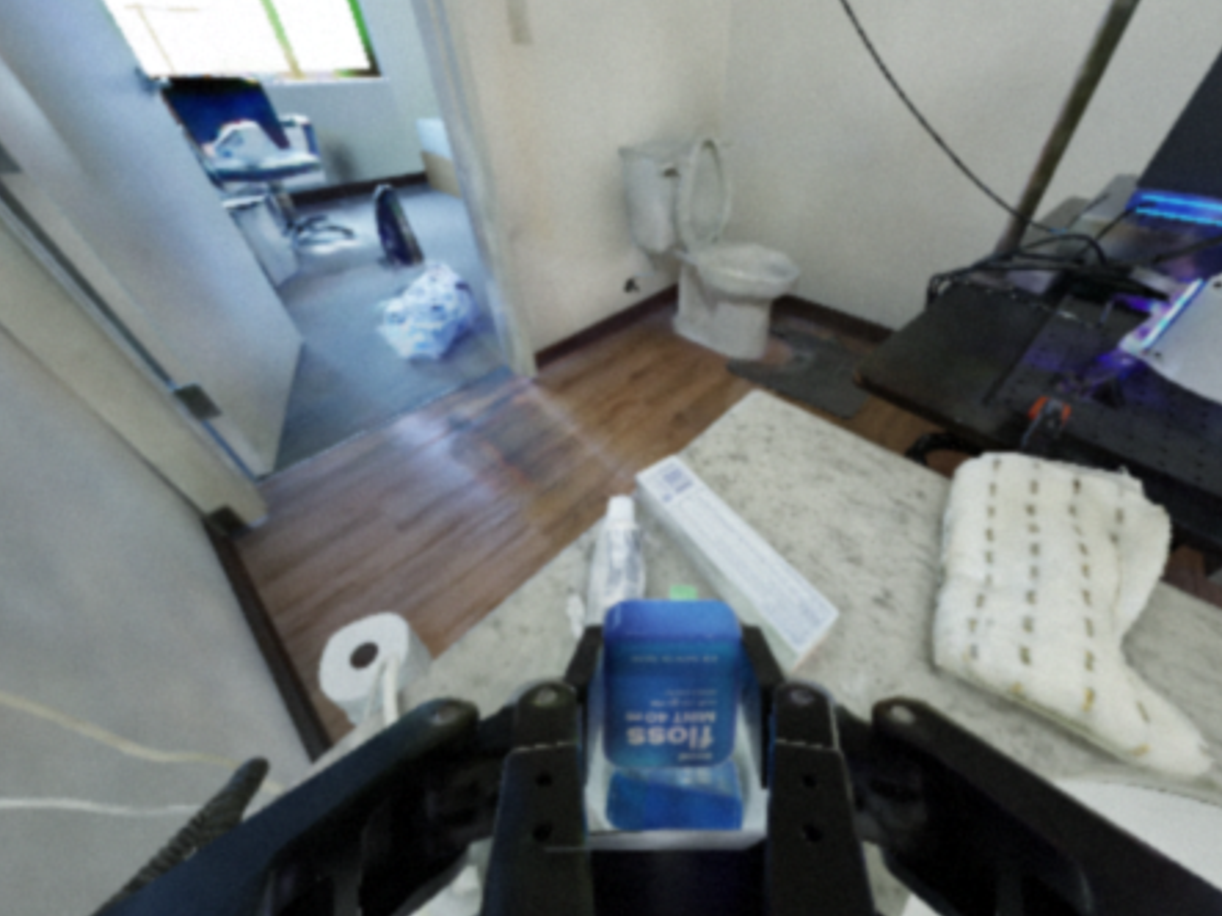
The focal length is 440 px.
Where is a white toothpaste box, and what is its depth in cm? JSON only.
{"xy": [762, 580], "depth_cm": 24.5}
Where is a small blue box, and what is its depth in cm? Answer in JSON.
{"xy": [655, 652], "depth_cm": 12.3}
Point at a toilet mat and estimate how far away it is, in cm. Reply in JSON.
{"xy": [837, 390], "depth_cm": 181.8}
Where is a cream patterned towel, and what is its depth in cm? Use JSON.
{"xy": [999, 619], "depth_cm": 22.7}
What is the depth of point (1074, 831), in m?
0.06
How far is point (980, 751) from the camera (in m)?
0.08
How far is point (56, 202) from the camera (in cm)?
89.7
